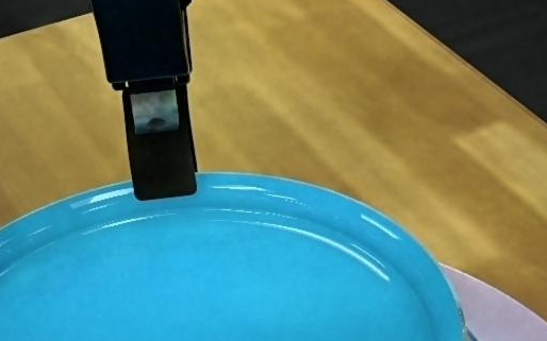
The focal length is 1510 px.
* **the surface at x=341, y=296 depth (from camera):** 47.9 centimeters
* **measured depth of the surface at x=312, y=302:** 47.8 centimeters
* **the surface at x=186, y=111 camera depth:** 51.8 centimeters
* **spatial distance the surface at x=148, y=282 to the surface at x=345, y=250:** 6.6 centimeters
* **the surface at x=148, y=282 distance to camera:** 49.3 centimeters
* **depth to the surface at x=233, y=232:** 51.2 centimeters
